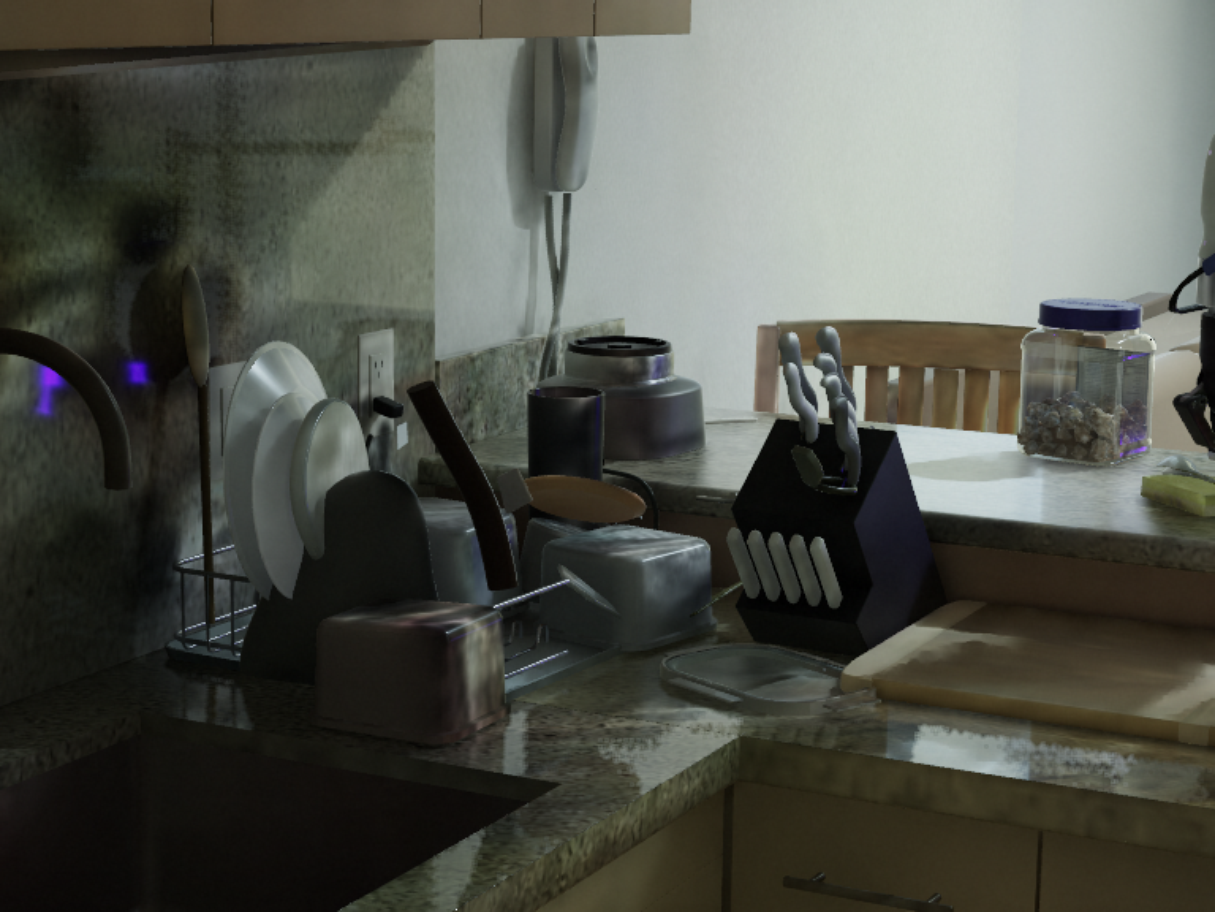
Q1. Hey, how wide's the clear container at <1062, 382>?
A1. 0.5 ft

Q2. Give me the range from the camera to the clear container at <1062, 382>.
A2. 9.1 ft

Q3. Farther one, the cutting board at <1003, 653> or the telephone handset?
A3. the telephone handset

